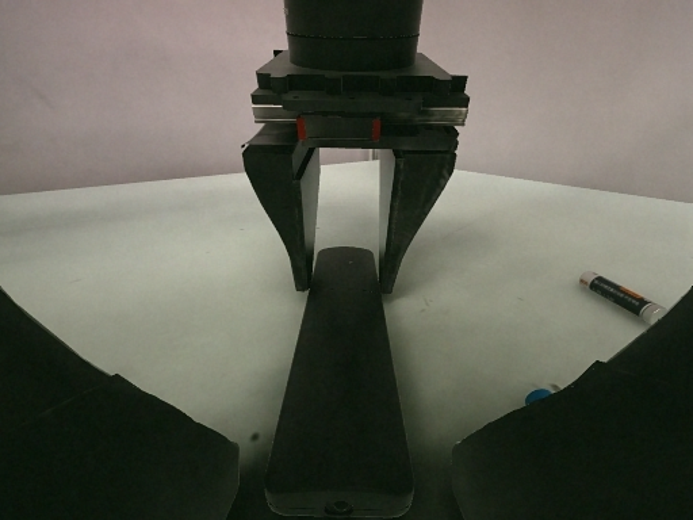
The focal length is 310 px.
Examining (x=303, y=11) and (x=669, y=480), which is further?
(x=303, y=11)

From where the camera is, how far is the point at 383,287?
0.165 m

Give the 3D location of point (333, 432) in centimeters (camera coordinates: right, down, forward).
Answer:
(-0.4, 4.8, 8.6)

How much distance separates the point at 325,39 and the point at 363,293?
4.26 inches

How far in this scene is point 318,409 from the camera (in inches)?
3.66

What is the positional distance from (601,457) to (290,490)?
0.212ft

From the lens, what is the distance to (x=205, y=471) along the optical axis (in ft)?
0.217

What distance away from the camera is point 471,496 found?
0.237 feet

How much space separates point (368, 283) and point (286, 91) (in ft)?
0.321

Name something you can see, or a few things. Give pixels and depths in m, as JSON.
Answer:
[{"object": "black remote control", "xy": [360, 408], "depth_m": 0.093}, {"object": "black battery", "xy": [639, 308], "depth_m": 0.159}]

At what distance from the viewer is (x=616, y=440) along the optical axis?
0.037m

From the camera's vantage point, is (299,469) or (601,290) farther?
(601,290)

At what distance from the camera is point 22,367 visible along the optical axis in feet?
0.105

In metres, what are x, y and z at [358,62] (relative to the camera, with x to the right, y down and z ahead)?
(0.004, -0.076, 0.119)

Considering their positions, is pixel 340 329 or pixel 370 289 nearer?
pixel 340 329

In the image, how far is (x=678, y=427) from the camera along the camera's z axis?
31 mm

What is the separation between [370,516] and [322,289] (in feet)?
0.322

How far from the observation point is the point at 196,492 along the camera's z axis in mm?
63
